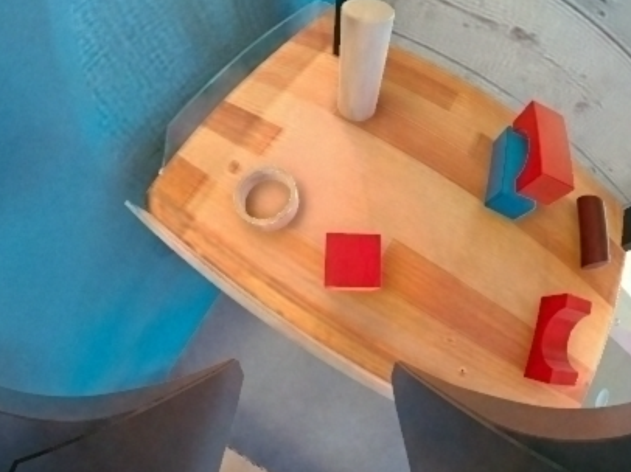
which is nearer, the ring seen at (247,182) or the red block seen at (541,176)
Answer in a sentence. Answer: I'd say the red block.
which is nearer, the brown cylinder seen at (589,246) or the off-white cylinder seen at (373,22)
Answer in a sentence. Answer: I'd say the off-white cylinder.
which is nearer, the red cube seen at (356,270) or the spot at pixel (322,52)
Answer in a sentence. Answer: I'd say the red cube seen at (356,270).
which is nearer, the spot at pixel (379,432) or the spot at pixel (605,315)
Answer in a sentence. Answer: I'd say the spot at pixel (605,315).
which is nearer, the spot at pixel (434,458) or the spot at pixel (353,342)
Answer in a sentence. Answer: I'd say the spot at pixel (434,458).
